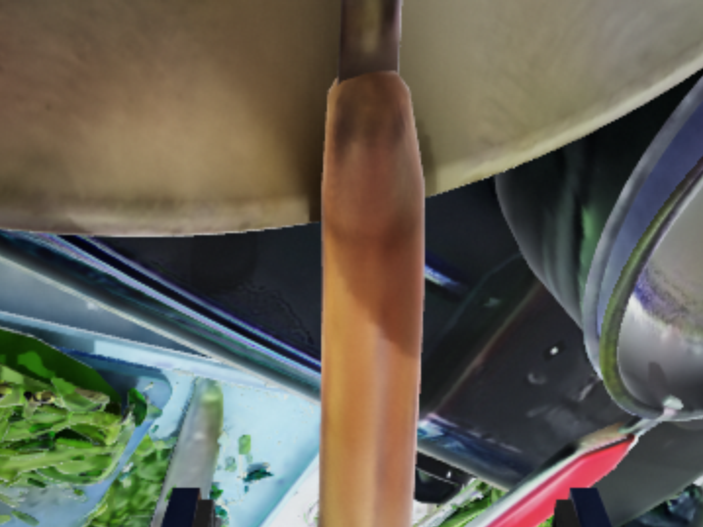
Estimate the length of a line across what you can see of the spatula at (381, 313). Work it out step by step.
Actual size ~ 1.6 cm
Edge pixels: (323, 312), (422, 314)
Size in the image = sqrt((422 - 323)**2 + (314 - 312)**2) = 99 px
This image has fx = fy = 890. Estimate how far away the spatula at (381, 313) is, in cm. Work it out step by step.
Distance = focal length * actual size / size in the image = 890 * 1.6 / 99 = 14.4 cm
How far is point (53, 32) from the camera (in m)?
0.13
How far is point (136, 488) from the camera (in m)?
0.49
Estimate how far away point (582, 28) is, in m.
0.16
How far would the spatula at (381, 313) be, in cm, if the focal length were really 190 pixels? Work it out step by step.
Distance = focal length * actual size / size in the image = 190 * 1.6 / 99 = 3.1 cm
